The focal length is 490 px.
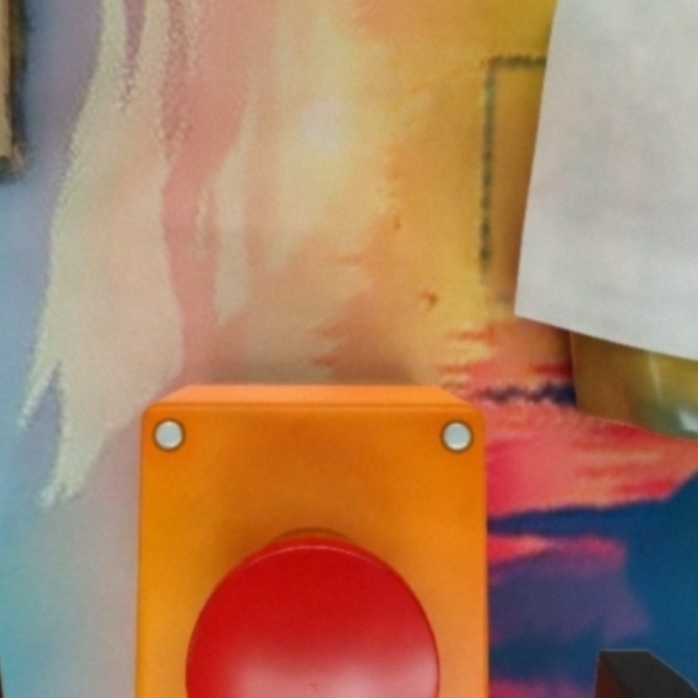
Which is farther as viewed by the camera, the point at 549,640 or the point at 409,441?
the point at 549,640

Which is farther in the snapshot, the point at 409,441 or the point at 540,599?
the point at 540,599

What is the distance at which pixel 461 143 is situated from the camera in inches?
6.45

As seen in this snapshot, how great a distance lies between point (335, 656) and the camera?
0.077 meters

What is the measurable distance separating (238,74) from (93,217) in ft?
0.227

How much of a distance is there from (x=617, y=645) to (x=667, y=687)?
124mm

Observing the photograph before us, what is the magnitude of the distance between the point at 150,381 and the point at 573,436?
141 mm

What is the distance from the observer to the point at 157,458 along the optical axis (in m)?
0.097

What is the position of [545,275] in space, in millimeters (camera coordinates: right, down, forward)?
(56, -22, 144)

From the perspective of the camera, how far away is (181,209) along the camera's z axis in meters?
0.157

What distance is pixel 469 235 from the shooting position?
165mm

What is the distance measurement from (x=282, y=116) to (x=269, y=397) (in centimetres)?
10.3

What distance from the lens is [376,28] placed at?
16.0 centimetres

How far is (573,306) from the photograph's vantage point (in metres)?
0.141

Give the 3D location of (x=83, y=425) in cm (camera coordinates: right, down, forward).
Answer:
(-8.8, 2.5, 15.7)

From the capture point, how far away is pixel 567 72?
4.97 inches

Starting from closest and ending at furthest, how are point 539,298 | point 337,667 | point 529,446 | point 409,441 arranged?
point 337,667 → point 409,441 → point 539,298 → point 529,446

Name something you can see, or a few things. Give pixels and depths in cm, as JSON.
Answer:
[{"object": "orange button box", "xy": [353, 689], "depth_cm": 7.8}]
